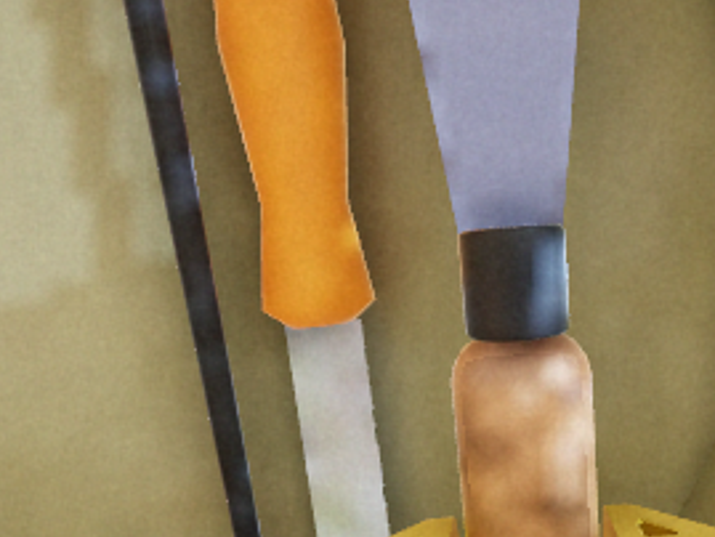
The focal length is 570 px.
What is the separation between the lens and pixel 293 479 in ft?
0.44

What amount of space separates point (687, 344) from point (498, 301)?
68 mm

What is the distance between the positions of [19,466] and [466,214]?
0.416 ft

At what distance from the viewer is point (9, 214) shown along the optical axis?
0.15 meters

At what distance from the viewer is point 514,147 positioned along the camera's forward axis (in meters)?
0.08

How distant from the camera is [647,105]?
0.11 m

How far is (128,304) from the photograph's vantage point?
0.14 metres

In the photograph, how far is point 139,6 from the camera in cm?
11.6

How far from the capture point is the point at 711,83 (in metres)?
0.11

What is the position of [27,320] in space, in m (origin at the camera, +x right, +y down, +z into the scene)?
(-0.068, 0.014, 0.150)

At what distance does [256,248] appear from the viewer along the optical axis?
5.35 inches

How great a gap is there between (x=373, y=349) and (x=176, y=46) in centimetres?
7.4

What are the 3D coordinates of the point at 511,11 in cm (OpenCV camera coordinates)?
(2.2, -3.4, 7.9)
